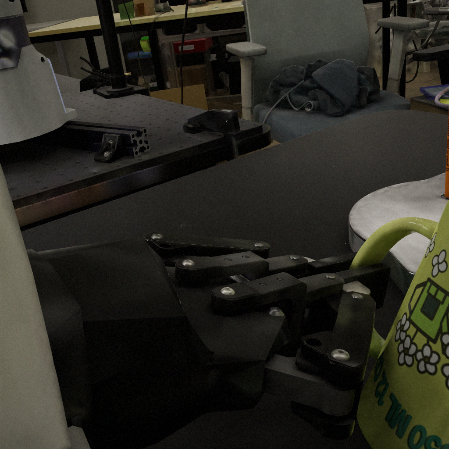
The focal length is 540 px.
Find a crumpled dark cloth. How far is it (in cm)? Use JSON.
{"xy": [341, 94], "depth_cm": 176.5}
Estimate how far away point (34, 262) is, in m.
0.153
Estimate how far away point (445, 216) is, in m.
0.197
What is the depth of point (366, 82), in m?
1.819
